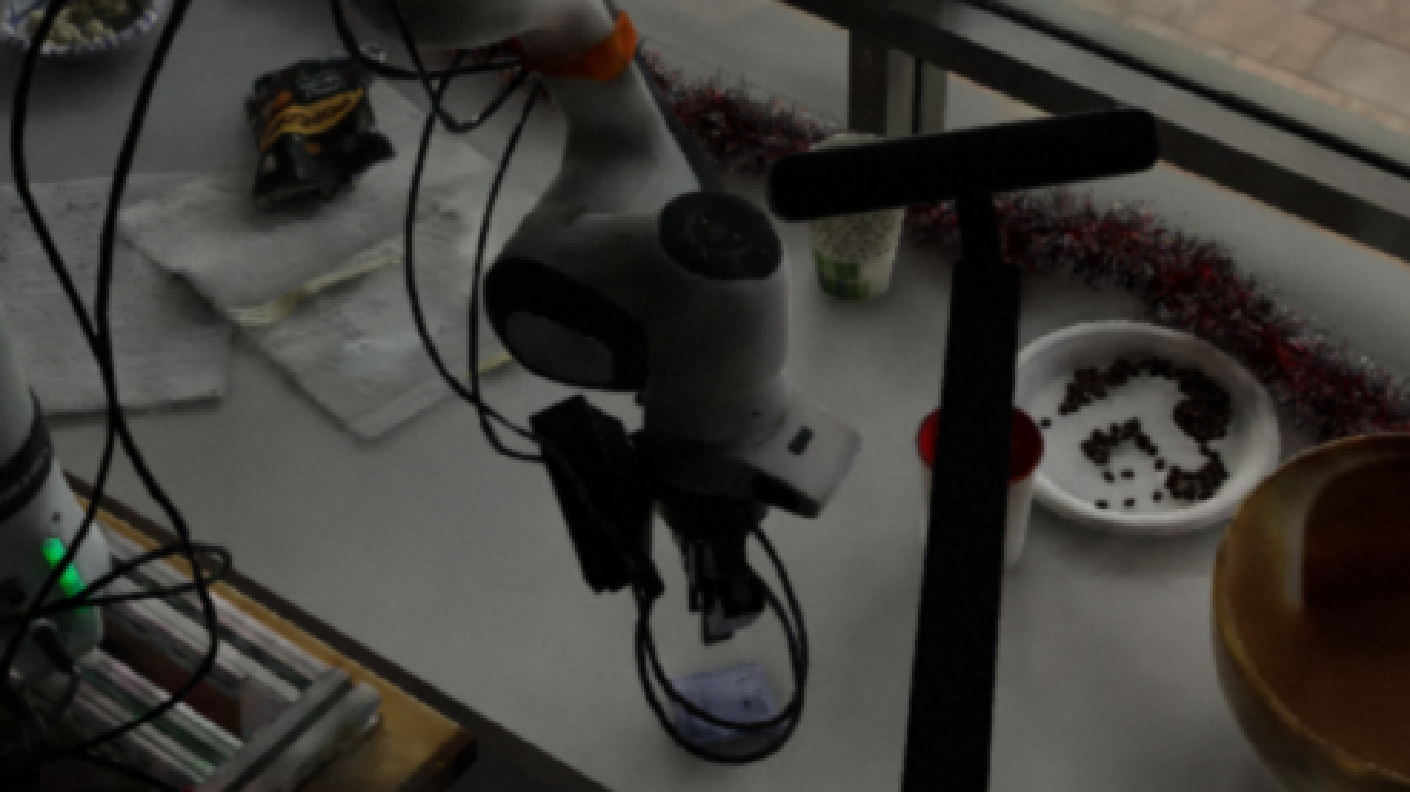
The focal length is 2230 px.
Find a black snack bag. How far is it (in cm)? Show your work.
Location: (293, 141)
Endpoints: (254, 145), (373, 114)
Span in pixels = √((373 − 254)² + (145 − 114)²) = 123 px
Real span ≈ 10.2 cm
Distance = focal length × real span / span in pixels = 2230 × 10.2 / 123 = 184.9 cm
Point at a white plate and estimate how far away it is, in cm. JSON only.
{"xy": [1128, 364], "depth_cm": 176.3}
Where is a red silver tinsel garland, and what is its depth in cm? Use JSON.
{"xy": [1128, 244], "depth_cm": 180.3}
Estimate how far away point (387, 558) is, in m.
1.585
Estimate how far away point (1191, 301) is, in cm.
179.0
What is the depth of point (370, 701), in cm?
140.4
